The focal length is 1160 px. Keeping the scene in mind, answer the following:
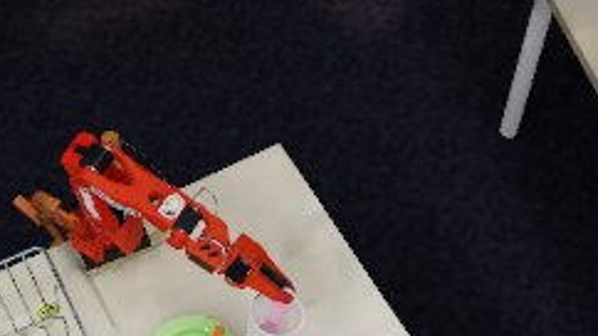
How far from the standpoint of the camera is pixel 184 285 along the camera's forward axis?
1704 millimetres

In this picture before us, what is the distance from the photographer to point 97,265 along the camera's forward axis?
167.8cm

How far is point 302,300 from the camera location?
5.546 ft

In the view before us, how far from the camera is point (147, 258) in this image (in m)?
1.728

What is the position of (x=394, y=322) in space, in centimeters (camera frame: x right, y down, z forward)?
(13.8, 22.5, 167.1)

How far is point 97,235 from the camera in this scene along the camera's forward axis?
1668 millimetres

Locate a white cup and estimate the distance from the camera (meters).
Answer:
(260, 307), 1.529 meters

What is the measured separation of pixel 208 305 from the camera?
168.8 centimetres

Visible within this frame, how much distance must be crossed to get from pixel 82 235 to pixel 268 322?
0.317 m

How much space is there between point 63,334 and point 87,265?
10.6 centimetres

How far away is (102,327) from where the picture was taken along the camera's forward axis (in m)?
1.671

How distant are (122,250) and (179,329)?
0.138m

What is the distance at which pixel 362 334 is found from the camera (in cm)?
166.2

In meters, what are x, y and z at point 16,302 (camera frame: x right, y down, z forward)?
(-0.410, 0.196, 1.692)

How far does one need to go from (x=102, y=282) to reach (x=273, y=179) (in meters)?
0.303
